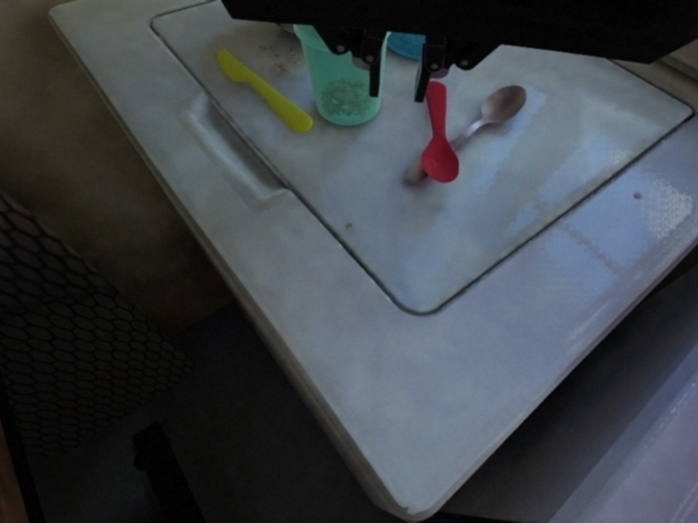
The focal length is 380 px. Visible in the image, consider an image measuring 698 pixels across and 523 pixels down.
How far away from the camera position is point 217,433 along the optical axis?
1102 millimetres

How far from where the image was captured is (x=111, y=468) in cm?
107.1

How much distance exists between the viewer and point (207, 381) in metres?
1.179

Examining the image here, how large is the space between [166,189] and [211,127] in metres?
0.092

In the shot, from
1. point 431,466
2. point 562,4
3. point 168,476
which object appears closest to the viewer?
point 562,4

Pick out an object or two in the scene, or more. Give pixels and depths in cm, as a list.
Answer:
- metal spoon [493,110]: 38.4 cm
- yellow utensil [224,57]: 44.7 cm
- red spoon [440,170]: 33.9 cm

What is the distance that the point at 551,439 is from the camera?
0.412 m

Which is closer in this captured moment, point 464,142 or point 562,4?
point 562,4

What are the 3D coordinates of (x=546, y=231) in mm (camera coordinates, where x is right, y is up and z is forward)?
(174, 26, 319)

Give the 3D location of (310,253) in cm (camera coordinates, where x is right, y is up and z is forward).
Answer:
(-2.9, 0.6, 31.5)

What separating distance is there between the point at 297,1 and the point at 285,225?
0.231 m

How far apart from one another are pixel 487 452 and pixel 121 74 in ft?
1.664

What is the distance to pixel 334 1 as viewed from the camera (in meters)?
0.104

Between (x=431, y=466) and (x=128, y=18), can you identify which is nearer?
(x=431, y=466)

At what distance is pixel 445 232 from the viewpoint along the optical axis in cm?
31.8

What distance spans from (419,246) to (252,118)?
0.220m

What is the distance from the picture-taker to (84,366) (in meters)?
0.913

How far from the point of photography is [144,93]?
42.5cm
